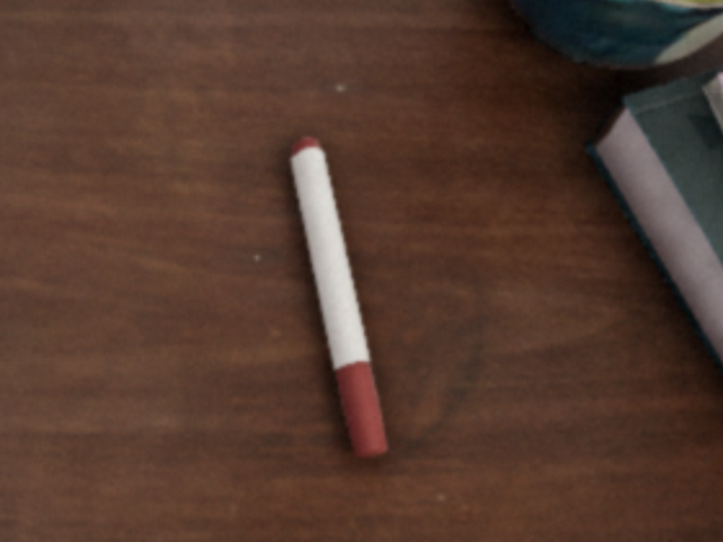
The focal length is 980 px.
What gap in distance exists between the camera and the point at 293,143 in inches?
15.32

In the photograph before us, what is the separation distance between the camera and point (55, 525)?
0.308 m

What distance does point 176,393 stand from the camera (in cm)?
33.6

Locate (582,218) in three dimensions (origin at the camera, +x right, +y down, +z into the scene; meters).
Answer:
(0.087, -0.021, 0.409)

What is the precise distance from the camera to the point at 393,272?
37.7 centimetres

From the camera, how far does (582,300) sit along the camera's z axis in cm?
39.3

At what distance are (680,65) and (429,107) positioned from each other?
0.399ft

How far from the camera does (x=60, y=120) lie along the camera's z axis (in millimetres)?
367

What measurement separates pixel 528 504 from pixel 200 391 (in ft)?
0.395

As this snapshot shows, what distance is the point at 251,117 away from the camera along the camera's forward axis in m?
0.389

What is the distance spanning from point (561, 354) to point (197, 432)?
0.140 metres

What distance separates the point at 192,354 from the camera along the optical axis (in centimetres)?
34.3

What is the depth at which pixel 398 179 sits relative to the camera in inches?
15.54

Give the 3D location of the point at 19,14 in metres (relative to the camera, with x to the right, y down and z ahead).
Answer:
(-0.138, -0.104, 0.381)

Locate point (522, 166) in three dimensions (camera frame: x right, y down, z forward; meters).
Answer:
(0.064, -0.043, 0.412)

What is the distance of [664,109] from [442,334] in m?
0.122
